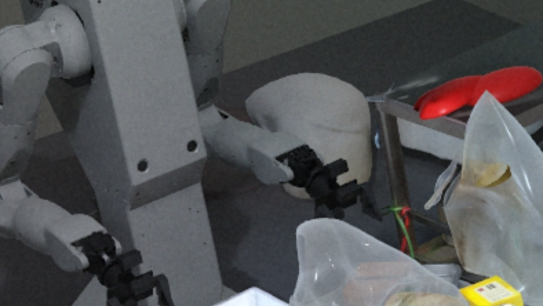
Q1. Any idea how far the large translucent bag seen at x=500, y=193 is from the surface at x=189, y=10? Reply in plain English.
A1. My estimate is 0.77 metres.

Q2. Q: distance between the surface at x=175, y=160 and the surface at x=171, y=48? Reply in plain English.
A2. They're about 0.24 metres apart.

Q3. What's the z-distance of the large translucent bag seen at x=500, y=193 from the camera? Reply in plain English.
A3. 4.37 metres, roughly.

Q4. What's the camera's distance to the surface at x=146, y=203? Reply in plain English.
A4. Estimated at 4.59 metres.

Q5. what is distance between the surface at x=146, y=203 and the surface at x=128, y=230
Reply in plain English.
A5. 0.07 metres or so.

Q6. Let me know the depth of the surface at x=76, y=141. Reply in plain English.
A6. The camera is 4.68 metres from the surface at x=76, y=141.

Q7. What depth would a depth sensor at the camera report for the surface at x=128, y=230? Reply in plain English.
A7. Somewhere near 4.61 metres.

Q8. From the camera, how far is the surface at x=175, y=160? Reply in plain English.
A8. I'd estimate 4.54 metres.

